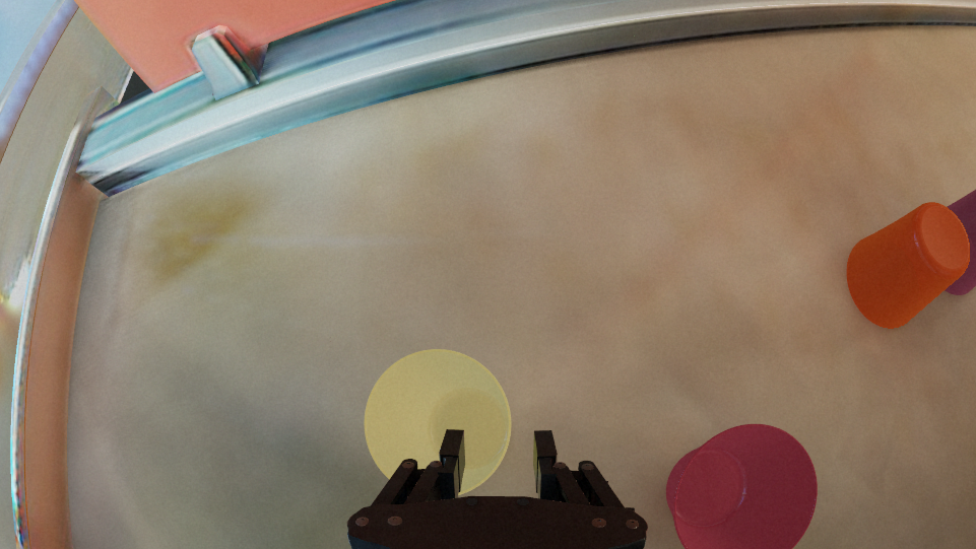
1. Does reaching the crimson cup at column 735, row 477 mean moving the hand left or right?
Right
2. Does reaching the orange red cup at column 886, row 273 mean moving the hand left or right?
Right
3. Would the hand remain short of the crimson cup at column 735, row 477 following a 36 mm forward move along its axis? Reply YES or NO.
YES
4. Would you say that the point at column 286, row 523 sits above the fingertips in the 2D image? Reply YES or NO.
NO
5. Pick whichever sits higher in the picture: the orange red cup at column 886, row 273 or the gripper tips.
The orange red cup at column 886, row 273
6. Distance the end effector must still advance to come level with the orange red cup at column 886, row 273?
~7.0 cm
